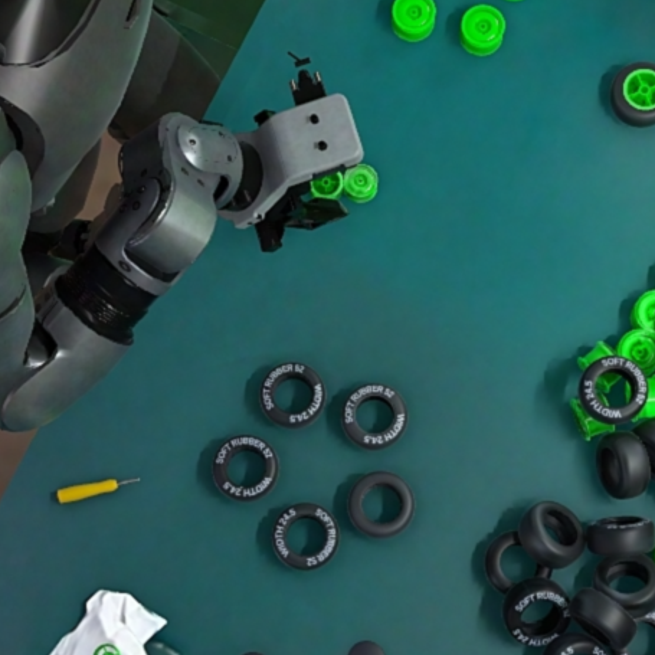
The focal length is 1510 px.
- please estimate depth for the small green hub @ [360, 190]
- Maybe 116.9 cm.
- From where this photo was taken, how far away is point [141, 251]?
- 95.3 cm from the camera.
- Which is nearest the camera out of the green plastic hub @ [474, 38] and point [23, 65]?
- Point [23, 65] is in front.
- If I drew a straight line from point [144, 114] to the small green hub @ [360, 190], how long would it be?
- About 22.9 cm apart.
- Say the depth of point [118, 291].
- I'd say 95.5 cm.
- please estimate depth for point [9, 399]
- Around 95.5 cm.
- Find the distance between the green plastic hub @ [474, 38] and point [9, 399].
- Around 48.0 cm.
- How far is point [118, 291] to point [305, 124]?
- Roughly 17.9 cm.
